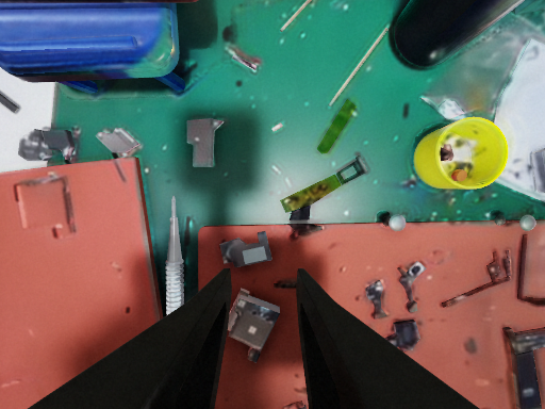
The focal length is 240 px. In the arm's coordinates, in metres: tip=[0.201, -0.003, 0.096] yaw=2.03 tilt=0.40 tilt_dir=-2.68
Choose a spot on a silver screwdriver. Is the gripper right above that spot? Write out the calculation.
Silver screwdriver: at (171, 291)
Where the gripper would land: (265, 256)
Error right in the image ≈ -0.060 m
Error up in the image ≈ -0.023 m
Image right, in the arm's axes = (cos(yaw), sin(yaw)) = (cos(2.03), sin(2.03)) = (-0.443, 0.896)
Image up, in the arm's axes = (-sin(yaw), cos(yaw)) = (-0.896, -0.443)
Move = error right × image right + error up × image up = -0.060 × (-0.443, 0.896) + (-0.023) × (-0.896, -0.443) = (0.047, -0.044) m
New position = tip + move = (0.201, -0.003) + (0.047, -0.044) = (0.248, -0.047) m
Distance to move = √(0.047² + (-0.044)²) = 0.064 m
Lined up (within 0.02 m)? 0.064 ≥ 0.02, so no
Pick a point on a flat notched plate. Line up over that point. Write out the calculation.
Flat notched plate: at (202, 132)
Where the gripper would land: (265, 256)
Error right in the image ≈ -0.041 m
Error up in the image ≈ 0.079 m
Image right, in the arm's axes = (cos(yaw), sin(yaw)) = (cos(2.03), sin(2.03)) = (-0.443, 0.896)
Image up, in the arm's axes = (-sin(yaw), cos(yaw)) = (-0.896, -0.443)
Move = error right × image right + error up × image up = -0.041 × (-0.443, 0.896) + 0.079 × (-0.896, -0.443) = (-0.053, -0.072) m
New position = tip + move = (0.201, -0.003) + (-0.053, -0.072) = (0.148, -0.075) m
Distance to move = √((-0.053)² + (-0.072)²) = 0.089 m
Lined up before moving (within 0.02 m)? 0.089 ≥ 0.02, so no
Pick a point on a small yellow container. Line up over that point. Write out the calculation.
Small yellow container: at (476, 145)
Where the gripper would land: (265, 256)
Error right in the image ≈ 0.133 m
Error up in the image ≈ 0.071 m
Image right, in the arm's axes = (cos(yaw), sin(yaw)) = (cos(2.03), sin(2.03)) = (-0.443, 0.896)
Image up, in the arm's axes = (-sin(yaw), cos(yaw)) = (-0.896, -0.443)
Move = error right × image right + error up × image up = 0.133 × (-0.443, 0.896) + 0.071 × (-0.896, -0.443) = (-0.123, 0.088) m
New position = tip + move = (0.201, -0.003) + (-0.123, 0.088) = (0.078, 0.085) m
Distance to move = √((-0.123)² + 0.088²) = 0.151 m
Lined up before moving (within 0.02 m)? 0.151 ≥ 0.02, so no
